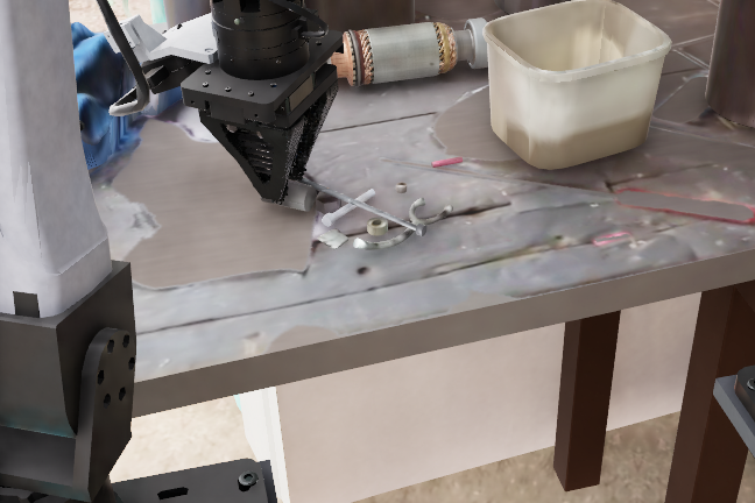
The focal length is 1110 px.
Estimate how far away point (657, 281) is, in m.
0.721
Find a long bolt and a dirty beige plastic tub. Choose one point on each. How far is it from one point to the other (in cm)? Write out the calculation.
Long bolt: pixel (422, 228), depth ~ 73.0 cm
Dirty beige plastic tub: pixel (585, 71), depth ~ 76.2 cm
Difference in the image plane ~ 15.6 cm
Depth difference = 76.2 - 73.0 = 3.2 cm
Straight-line distance = sqrt(difference in the image plane**2 + depth difference**2) = sqrt(15.6**2 + 3.2**2) = 15.9 cm
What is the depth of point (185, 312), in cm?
68.7
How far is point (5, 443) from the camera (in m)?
0.479
